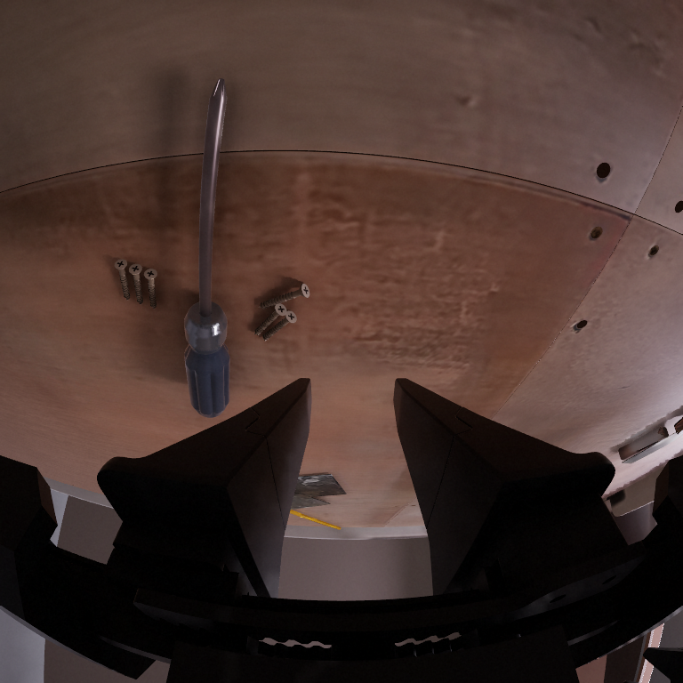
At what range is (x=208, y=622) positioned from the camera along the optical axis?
4.0cm

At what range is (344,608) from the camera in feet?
0.17

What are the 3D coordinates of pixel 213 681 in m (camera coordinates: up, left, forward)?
(-0.038, 0.014, 0.024)

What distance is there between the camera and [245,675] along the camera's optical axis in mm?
25

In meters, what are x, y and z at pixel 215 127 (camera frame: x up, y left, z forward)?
(0.069, 0.041, 0.094)

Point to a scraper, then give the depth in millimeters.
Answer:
[308, 484], 420 millimeters

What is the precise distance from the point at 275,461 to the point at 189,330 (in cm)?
10.8

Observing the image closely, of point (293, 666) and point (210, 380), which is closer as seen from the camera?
point (293, 666)

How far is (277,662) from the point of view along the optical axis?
0.090 ft

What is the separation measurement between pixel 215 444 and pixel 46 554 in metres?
0.06

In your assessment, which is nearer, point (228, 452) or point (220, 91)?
point (228, 452)

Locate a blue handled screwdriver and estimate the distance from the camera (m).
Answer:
(205, 333), 0.161 m

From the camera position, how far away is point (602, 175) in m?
0.11

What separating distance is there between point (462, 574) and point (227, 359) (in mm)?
161

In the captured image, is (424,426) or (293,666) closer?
(293,666)

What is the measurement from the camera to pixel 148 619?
0.04m

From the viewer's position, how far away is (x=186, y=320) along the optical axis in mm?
162

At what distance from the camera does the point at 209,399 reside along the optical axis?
20.4 centimetres

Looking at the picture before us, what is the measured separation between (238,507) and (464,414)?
0.184ft
